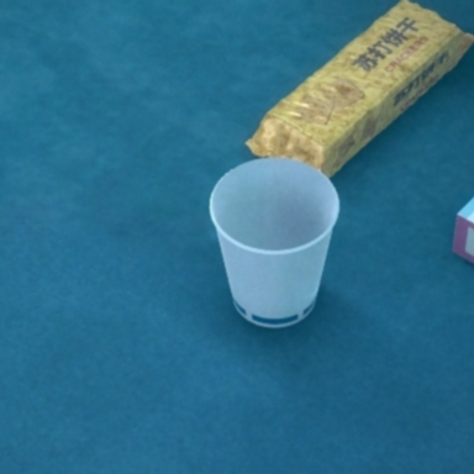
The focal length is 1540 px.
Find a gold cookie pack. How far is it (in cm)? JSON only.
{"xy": [398, 56], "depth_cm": 112.7}
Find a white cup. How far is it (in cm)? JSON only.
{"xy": [275, 237], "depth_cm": 103.8}
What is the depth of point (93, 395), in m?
0.991
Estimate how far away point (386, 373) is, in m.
0.990
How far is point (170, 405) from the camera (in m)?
0.983
